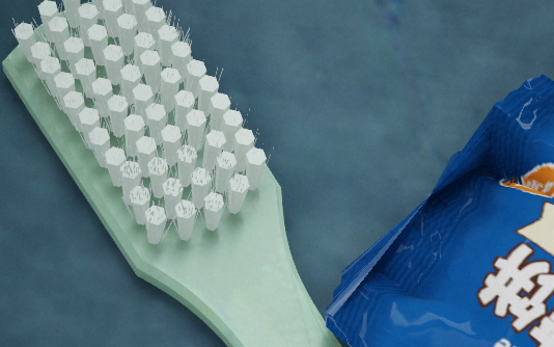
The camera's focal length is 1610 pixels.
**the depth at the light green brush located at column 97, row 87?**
about 308 millimetres

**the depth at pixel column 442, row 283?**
about 292 millimetres

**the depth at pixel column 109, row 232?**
about 308 millimetres

